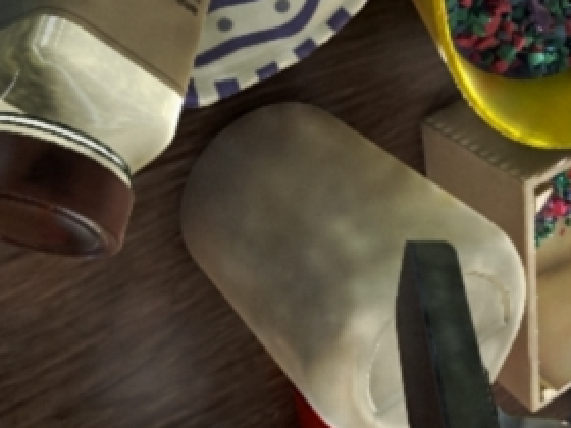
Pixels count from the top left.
The spot at pixel x=502, y=11 appears at a camera distance of 29 cm.
The distance between the lens and the spot at pixel x=119, y=13 is 18 cm.
Measured in 3D, the distance from the spot at pixel x=37, y=412 to the spot at pixel x=502, y=11 is 23 cm.
From where the picture was taken, the spot at pixel x=315, y=31 is about 24 cm away.
